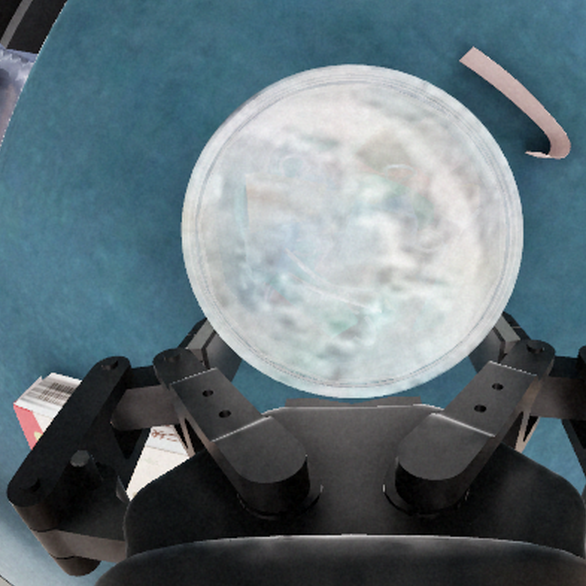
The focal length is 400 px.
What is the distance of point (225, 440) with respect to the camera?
0.066 m

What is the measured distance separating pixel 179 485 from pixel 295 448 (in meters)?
0.024

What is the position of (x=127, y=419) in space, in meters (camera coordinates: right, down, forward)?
(-0.049, 0.037, 0.108)

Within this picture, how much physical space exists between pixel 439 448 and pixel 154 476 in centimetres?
18.5

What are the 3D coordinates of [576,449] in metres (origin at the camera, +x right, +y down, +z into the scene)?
(0.074, 0.044, 0.084)

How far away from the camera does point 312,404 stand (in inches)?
3.52

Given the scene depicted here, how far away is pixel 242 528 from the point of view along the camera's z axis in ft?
0.188

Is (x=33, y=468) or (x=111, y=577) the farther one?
(x=33, y=468)

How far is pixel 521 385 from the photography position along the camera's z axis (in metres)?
0.074

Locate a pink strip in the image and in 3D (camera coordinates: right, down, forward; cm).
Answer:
(559,136), at (11.0, -6.5, 13.2)

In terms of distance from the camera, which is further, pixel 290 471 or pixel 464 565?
pixel 290 471

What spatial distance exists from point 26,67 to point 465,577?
48.9cm

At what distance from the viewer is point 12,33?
6.59 inches

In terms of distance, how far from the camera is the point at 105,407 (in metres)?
0.090

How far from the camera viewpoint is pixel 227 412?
79 mm

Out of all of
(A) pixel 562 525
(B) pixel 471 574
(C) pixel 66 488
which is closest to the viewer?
(B) pixel 471 574

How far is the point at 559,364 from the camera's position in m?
0.094

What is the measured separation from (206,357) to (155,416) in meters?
0.024
